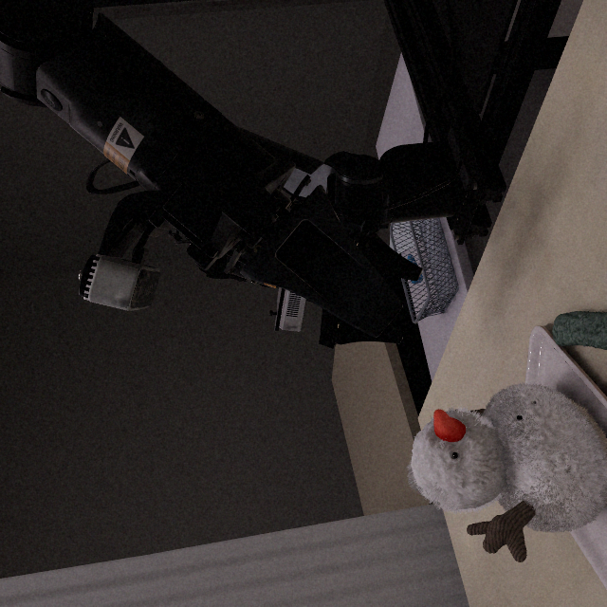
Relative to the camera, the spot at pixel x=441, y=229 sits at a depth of 1.361 m.
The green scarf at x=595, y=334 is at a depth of 0.767 m.
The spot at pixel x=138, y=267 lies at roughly 0.391 m from the camera.
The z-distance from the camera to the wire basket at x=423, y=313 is 1.372 m.
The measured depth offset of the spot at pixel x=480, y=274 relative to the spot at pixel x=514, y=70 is 0.172 m.
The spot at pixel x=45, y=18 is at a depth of 0.398 m.
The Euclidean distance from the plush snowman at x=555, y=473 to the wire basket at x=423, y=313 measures 0.628 m.
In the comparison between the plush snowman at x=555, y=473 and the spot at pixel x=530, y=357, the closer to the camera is the plush snowman at x=555, y=473.
